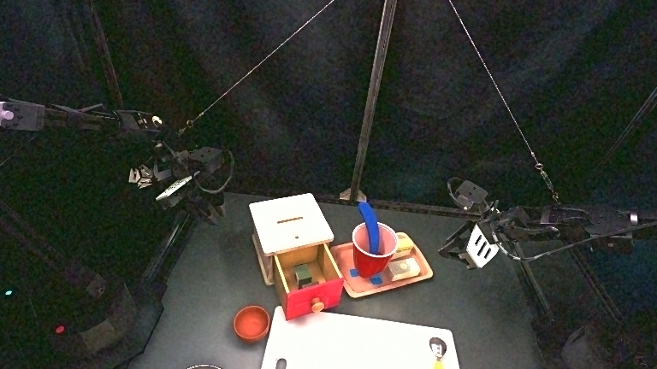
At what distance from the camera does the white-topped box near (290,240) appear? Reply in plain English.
From the lens, the white-topped box near (290,240) is about 27.6 inches away.
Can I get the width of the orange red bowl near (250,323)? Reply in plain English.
A gripper closing on the orange red bowl near (250,323) needs an opening of about 2.6 inches.
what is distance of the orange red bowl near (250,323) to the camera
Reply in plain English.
Relative to the camera, the orange red bowl near (250,323) sits at a depth of 26.2 inches.
